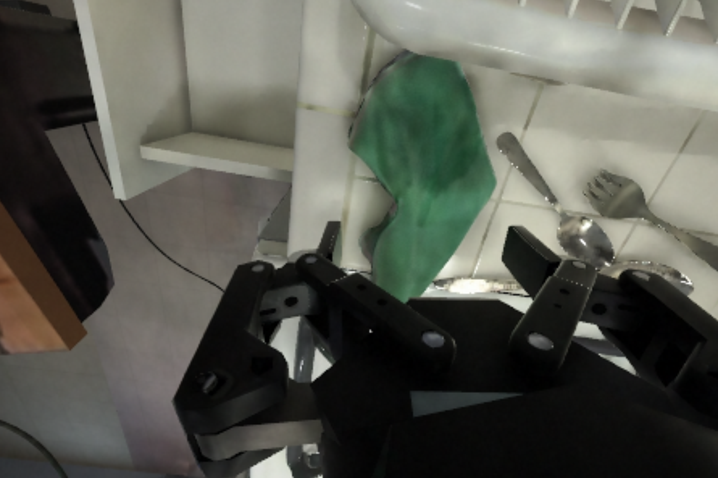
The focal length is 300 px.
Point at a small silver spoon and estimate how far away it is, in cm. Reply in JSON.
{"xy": [571, 231], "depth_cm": 23.8}
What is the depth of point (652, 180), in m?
0.22
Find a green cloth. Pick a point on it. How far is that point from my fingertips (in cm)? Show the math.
Where the fingertips would meet: pixel (419, 228), depth ≈ 17.1 cm
Green cloth: pixel (426, 168), depth ≈ 18.5 cm
Ahead = object depth - fingertip depth = 18.5 - 17.1 = 1.4 cm
Right of the fingertips ≈ 0.7 cm
Down from the fingertips ≈ -3.7 cm
Straight-line distance = √(ahead² + right² + down²) = √(1.4² + 0.7² + (-3.7)²) = 4.0 cm
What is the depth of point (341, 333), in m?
0.10
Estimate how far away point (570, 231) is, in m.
0.24
